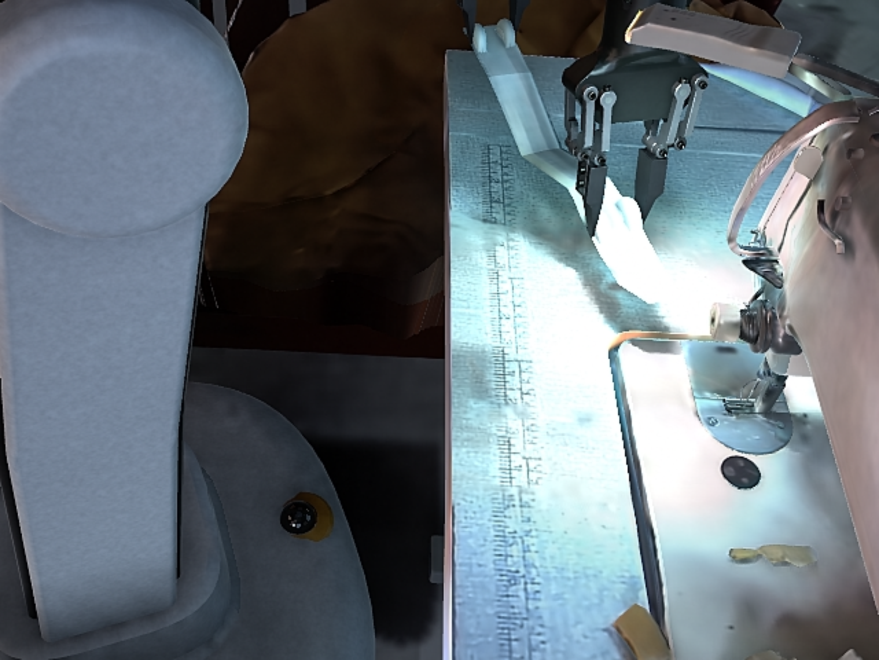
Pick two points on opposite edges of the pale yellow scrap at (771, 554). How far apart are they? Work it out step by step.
Actual span ≈ 5.3 cm
Edge pixels: (729, 552), (817, 557)
Span in pixels = √((817 − 729)² + (557 − 552)²) = 88 px
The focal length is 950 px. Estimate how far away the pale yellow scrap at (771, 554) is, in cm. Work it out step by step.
Distance = focal length × actual span / span in pixels = 950 × 5.3 / 88 = 57.2 cm
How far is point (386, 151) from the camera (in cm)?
104.7
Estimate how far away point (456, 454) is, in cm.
59.6
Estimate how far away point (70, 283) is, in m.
0.578
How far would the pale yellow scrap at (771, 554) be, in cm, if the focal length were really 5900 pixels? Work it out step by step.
Distance = focal length × actual span / span in pixels = 5900 × 5.3 / 88 = 355.3 cm
